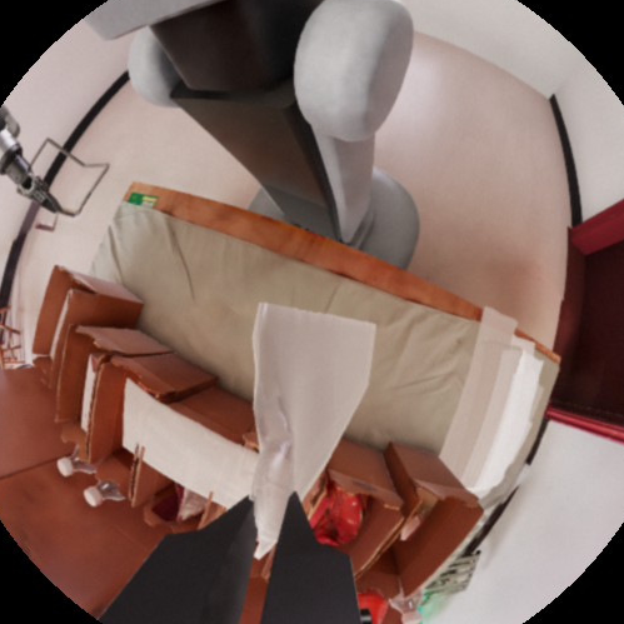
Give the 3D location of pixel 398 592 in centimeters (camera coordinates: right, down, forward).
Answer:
(14.2, 46.2, 22.4)

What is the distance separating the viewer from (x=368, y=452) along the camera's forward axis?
0.399 meters

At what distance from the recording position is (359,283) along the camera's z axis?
45.9 cm

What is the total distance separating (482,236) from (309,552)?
124.0cm

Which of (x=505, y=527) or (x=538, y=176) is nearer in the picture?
(x=505, y=527)

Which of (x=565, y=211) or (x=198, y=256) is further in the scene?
(x=565, y=211)

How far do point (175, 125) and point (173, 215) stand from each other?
50.56 inches

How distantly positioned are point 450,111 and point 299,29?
5.091 feet

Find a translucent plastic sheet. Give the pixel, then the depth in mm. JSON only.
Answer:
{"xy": [333, 350], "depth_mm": 150}

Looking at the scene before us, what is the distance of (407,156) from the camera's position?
1.011 metres

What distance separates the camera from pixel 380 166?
1015mm

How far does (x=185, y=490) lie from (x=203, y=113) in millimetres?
496

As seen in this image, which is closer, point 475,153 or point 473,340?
point 473,340

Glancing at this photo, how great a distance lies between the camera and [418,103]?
1.048 meters

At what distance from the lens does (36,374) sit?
0.329 metres

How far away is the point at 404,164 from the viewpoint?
1007 mm

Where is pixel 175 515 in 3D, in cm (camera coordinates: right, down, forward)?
(-21.6, 32.2, 27.7)

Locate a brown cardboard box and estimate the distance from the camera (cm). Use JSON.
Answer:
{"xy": [78, 369], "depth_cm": 33.1}

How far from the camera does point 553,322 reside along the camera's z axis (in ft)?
2.827
